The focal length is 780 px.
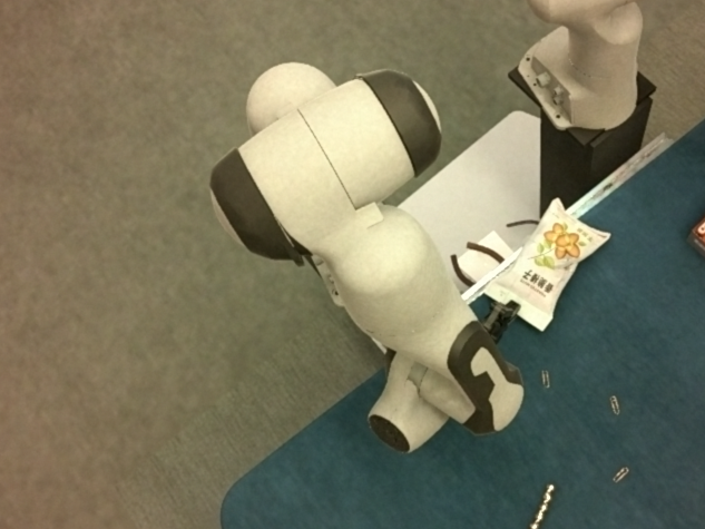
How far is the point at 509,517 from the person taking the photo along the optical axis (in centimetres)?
117.6

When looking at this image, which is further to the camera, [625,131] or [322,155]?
[625,131]

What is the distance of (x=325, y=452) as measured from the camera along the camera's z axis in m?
1.274

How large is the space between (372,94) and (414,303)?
194mm

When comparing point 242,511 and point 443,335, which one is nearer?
point 443,335

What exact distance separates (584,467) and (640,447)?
9.2 centimetres

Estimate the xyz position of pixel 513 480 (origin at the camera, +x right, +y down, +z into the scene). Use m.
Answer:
(0.250, 0.334, 1.193)

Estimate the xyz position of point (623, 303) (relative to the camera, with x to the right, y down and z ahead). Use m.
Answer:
(0.441, 0.063, 1.248)

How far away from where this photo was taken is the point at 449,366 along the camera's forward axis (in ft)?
2.694

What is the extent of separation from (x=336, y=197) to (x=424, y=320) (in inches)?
6.34

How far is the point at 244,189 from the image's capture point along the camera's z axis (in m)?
0.675

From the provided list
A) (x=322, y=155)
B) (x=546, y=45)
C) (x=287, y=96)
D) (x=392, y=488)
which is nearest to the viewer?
(x=322, y=155)

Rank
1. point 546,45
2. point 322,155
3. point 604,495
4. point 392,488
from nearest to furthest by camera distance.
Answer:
point 322,155 < point 604,495 < point 392,488 < point 546,45

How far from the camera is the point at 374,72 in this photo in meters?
0.707

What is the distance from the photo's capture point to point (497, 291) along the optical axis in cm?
126.9

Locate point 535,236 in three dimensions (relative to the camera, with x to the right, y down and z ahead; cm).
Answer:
(30.3, -4.6, 128.3)

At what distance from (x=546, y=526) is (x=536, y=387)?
21.2 centimetres

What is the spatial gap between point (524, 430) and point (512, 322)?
0.582 feet

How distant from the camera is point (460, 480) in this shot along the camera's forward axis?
1211 mm

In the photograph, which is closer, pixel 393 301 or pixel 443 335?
pixel 393 301

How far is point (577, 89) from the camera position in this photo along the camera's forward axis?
1.285m

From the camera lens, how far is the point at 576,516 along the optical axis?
3.790 feet

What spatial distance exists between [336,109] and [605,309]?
74.1 centimetres
